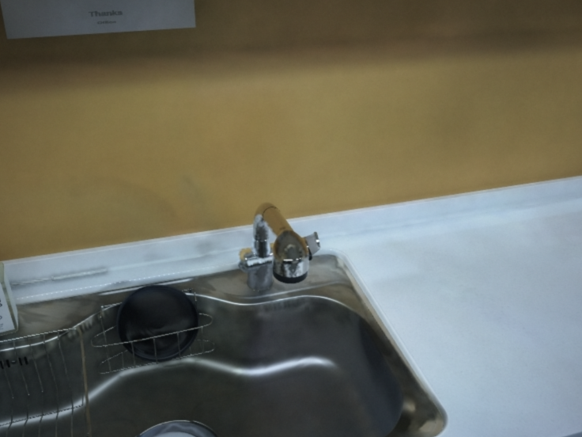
The estimated distance from the sink faucet at (262,256) to the metal rack at (29,336) is 17.4 inches.
The estimated distance from the surface at (177,366) to the surface at (73,270) is 11.6 inches.
The estimated distance from the long white strip at (92,272) to the surface at (234,70) is 19.4 inches.
The estimated distance from the surface at (126,226) to the surface at (471,325) is 27.4 inches.
